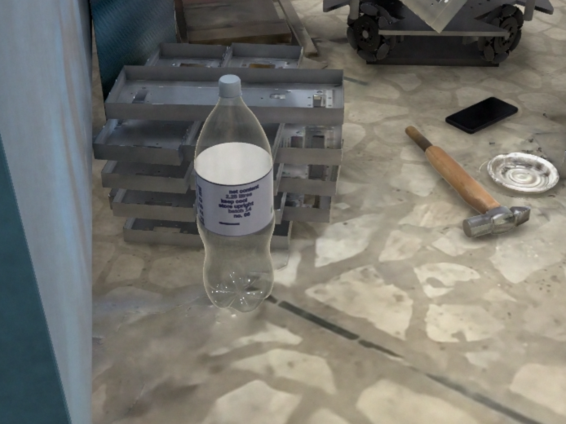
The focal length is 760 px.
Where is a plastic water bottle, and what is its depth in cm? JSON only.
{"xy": [227, 164], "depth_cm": 97.3}
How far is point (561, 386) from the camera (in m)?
1.011
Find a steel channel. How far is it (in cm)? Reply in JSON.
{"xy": [187, 84], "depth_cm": 131.1}
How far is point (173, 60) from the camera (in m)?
1.457
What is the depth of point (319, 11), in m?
2.102
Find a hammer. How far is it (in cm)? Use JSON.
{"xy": [495, 221], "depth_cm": 125.4}
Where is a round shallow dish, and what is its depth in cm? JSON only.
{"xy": [532, 171], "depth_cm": 142.6}
